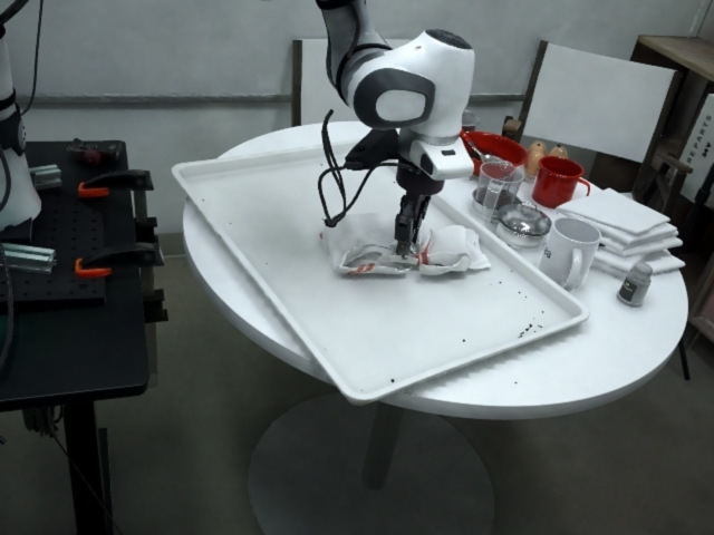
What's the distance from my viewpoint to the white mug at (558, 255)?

1.16 meters.

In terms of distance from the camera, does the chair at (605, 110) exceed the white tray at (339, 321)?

Yes.

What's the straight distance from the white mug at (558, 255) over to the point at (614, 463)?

0.94 meters.

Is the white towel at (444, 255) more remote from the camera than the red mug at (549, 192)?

No.

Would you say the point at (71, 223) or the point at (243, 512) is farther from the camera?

The point at (243, 512).

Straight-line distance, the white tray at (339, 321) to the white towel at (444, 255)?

0.23 meters.

